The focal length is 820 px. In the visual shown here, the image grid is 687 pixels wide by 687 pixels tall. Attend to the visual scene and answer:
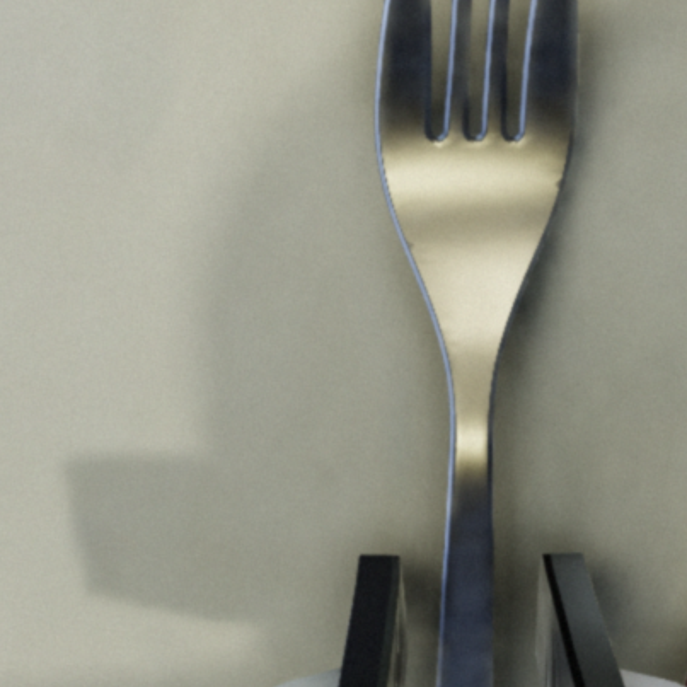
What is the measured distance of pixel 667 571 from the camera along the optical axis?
141 millimetres

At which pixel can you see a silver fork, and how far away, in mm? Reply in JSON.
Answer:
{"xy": [457, 254], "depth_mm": 119}

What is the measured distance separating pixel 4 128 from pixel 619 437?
0.345 ft

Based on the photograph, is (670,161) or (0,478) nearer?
(670,161)

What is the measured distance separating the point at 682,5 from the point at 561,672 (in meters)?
0.096

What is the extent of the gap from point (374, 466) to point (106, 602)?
0.057 meters

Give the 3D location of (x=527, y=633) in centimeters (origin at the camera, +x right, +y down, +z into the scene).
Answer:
(3.4, 5.3, 14.9)

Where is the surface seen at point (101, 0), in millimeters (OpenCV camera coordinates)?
(-33, -47, 115)

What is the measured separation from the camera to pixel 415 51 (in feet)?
0.352

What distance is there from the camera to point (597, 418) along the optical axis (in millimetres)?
131

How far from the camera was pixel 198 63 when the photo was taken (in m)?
0.117

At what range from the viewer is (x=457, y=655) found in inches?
5.50

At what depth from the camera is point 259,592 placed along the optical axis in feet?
0.494

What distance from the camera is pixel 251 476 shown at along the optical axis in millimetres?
141

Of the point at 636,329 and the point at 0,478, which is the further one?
the point at 0,478

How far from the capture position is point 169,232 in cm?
12.7

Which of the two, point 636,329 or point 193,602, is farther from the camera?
point 193,602

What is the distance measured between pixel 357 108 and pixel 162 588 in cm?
9.2
